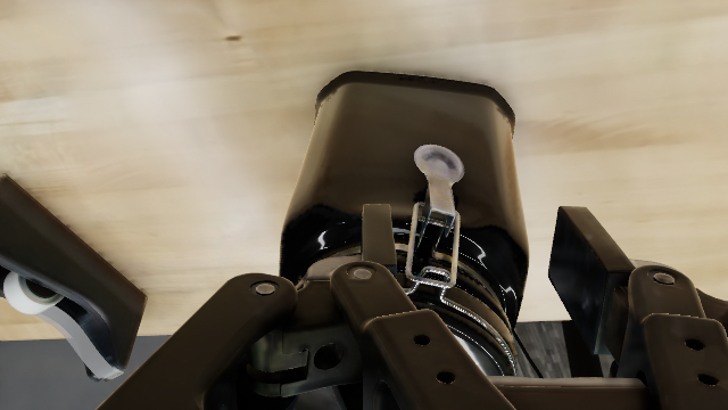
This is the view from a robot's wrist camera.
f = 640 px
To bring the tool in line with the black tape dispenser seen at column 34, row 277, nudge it left.
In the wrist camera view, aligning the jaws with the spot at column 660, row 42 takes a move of 0.137 m right and 0.025 m up.
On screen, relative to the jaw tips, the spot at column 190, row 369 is lower.
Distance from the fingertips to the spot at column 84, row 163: 0.353 m.
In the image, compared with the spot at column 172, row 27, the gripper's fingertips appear lower.
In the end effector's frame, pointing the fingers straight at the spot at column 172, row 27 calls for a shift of 0.138 m left and 0.029 m up.
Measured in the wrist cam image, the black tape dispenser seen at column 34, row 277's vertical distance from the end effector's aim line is 0.142 m down.
